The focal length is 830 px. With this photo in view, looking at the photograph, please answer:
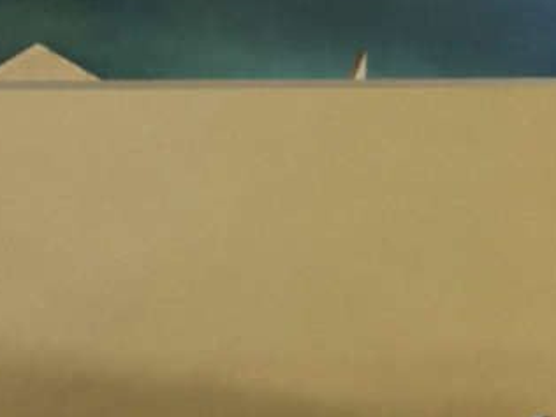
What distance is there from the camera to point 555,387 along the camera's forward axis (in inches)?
4.55

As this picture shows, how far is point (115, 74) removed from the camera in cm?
53.1

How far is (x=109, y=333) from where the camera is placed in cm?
10.8

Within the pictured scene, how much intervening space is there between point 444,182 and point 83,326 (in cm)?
5.0

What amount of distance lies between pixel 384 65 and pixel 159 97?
18.16 inches

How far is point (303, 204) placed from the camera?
0.101 metres

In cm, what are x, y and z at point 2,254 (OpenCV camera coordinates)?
(-3.4, 0.6, 10.2)

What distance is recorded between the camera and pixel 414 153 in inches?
3.87

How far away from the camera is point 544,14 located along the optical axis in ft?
1.914

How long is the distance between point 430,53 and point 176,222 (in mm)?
474

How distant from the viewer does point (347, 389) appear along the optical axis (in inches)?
4.50

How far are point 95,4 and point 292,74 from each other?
154mm

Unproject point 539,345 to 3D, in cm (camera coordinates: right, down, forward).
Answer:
(3.5, 1.9, 11.2)

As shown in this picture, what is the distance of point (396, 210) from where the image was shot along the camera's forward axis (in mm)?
102

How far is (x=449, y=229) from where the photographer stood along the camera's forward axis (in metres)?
0.103

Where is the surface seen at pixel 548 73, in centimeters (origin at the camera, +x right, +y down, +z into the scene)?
(17.0, -8.4, 53.9)
